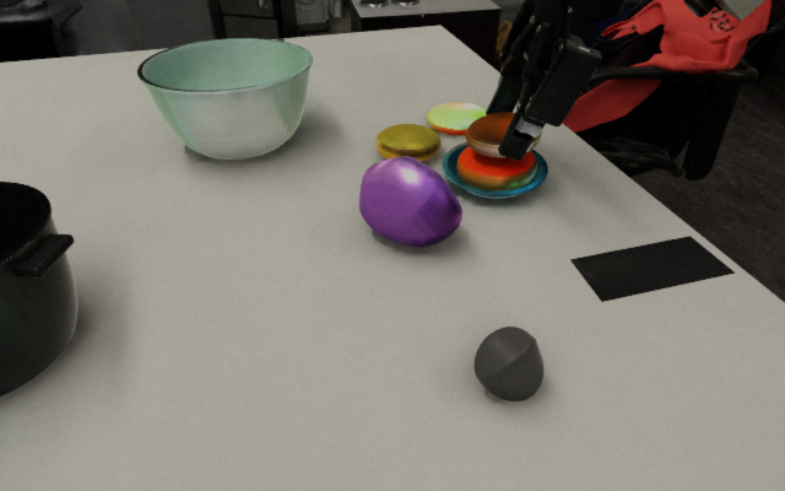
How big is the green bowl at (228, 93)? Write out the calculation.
True size: about 13.8 cm
Edge pixels: (152, 98), (306, 98)
Size in pixels = 306 - 152 = 154 px
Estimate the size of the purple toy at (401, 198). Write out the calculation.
True size: about 8.0 cm
Edge pixels: (361, 178), (457, 226)
Size in pixels = sqrt((457 - 361)^2 + (226 - 178)^2) = 107 px
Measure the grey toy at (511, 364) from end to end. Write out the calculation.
True size: about 4.3 cm
Edge pixels: (485, 338), (538, 391)
Size in pixels = sqrt((538 - 485)^2 + (391 - 338)^2) = 75 px
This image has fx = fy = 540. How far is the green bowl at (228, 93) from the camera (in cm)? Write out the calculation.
Distance from the camera = focal length * true size / size in pixels = 540 * 13.8 / 154 = 48.4 cm
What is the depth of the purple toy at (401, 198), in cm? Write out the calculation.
Distance from the camera = focal length * true size / size in pixels = 540 * 8.0 / 107 = 40.4 cm
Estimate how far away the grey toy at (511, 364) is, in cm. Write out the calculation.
Distance from the camera = focal length * true size / size in pixels = 540 * 4.3 / 75 = 31.0 cm
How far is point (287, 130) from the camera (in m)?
0.529
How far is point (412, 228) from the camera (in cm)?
39.1
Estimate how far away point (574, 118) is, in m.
1.163
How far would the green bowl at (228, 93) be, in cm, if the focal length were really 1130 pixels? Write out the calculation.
Distance from the camera = focal length * true size / size in pixels = 1130 * 13.8 / 154 = 101.3 cm
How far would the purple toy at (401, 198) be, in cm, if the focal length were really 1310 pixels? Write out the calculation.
Distance from the camera = focal length * true size / size in pixels = 1310 * 8.0 / 107 = 97.9 cm
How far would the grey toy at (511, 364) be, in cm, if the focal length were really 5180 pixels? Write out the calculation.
Distance from the camera = focal length * true size / size in pixels = 5180 * 4.3 / 75 = 297.0 cm
